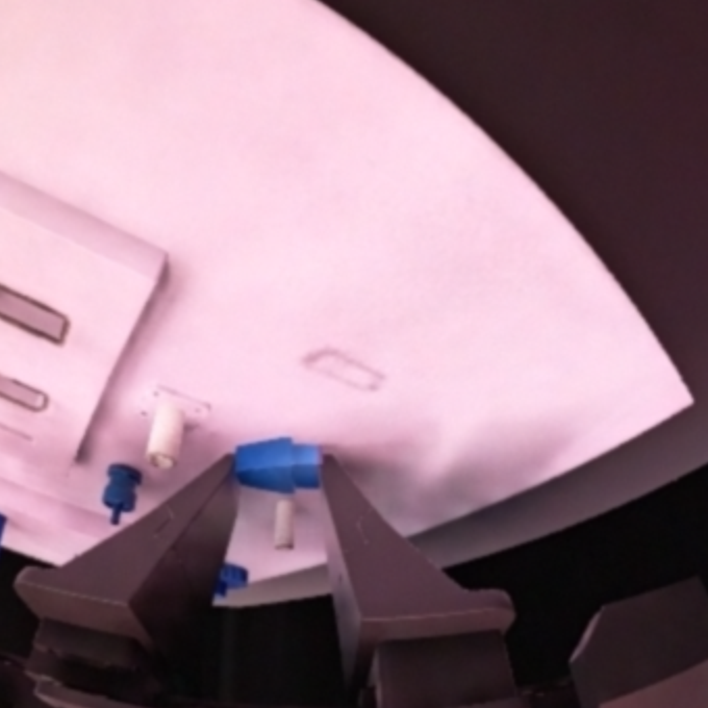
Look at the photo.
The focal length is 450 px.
Operator: The blue stepped cylinder seen at x=125, y=477 — depth in meters? Roughly is fine.
Robot: 0.14
Operator: How far is the blue stepped cylinder seen at x=125, y=477 located from the blue block seen at x=286, y=475 in meters? Roughly is fine.
Robot: 0.07
Operator: Roughly how much farther back than the blue block seen at x=286, y=475 is pixel x=559, y=513 in meters? Roughly is fine.
Robot: 0.10
Operator: What distance separates pixel x=305, y=192 from the camera in meters? Roughly is fine.
Robot: 0.07
